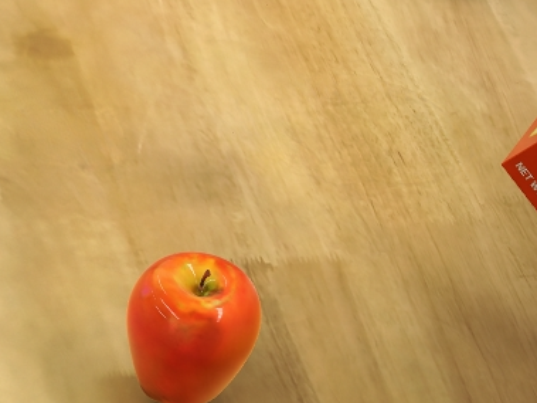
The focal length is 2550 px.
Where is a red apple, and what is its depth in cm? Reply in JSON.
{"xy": [214, 302], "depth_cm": 138.0}
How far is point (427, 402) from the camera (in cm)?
147.2
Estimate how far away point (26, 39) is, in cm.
163.6
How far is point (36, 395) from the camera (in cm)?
142.2
